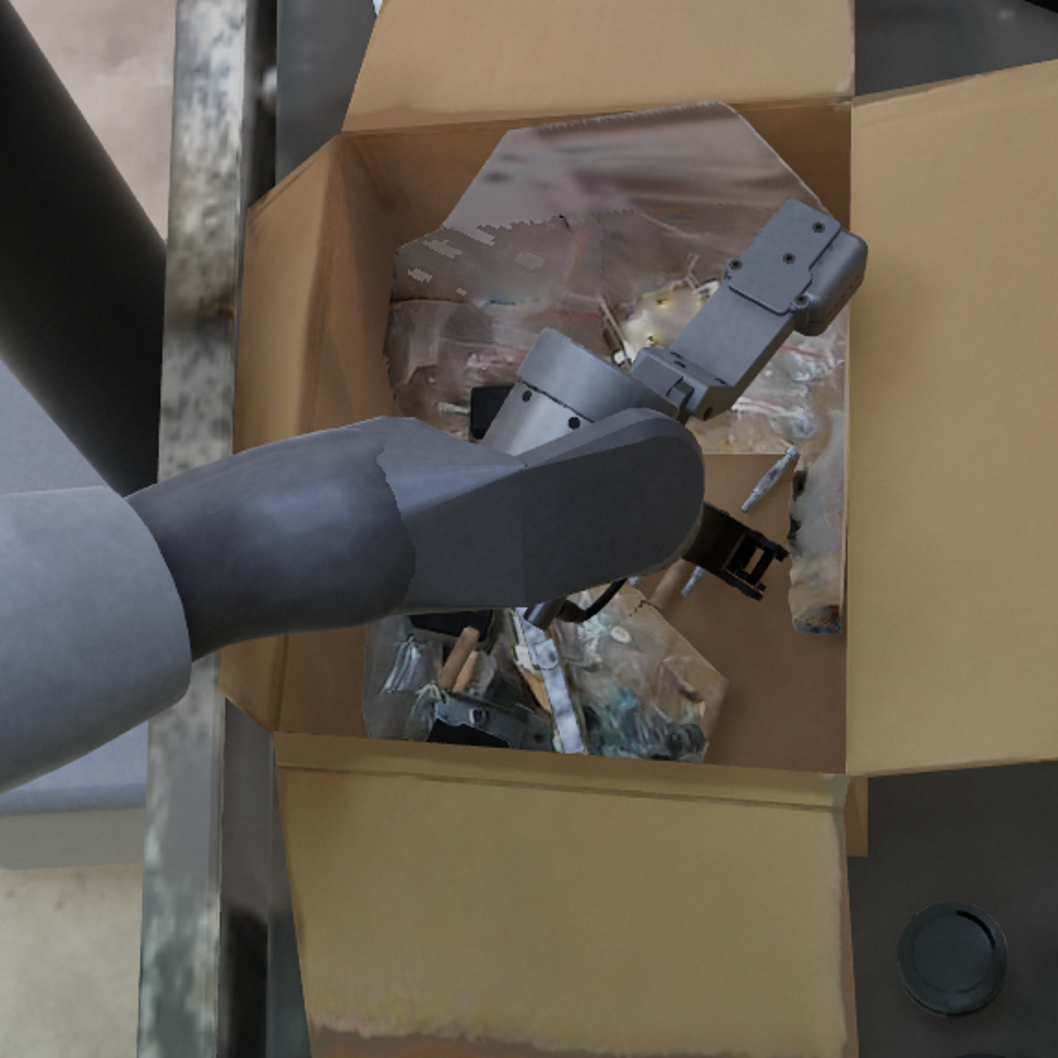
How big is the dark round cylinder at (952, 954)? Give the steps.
Physical size: about 5.0 cm
Edges: (952, 901), (952, 1019)
Size in the image = 1019 - 901 = 118 px
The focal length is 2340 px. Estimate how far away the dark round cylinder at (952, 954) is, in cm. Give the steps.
Distance = focal length * physical size / size in the image = 2340 * 5.0 / 118 = 99.2 cm
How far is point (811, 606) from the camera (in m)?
1.06
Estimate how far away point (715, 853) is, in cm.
92.0
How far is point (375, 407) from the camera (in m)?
1.12
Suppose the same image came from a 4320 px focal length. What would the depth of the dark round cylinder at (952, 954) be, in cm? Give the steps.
Distance = focal length * physical size / size in the image = 4320 * 5.0 / 118 = 183.1 cm
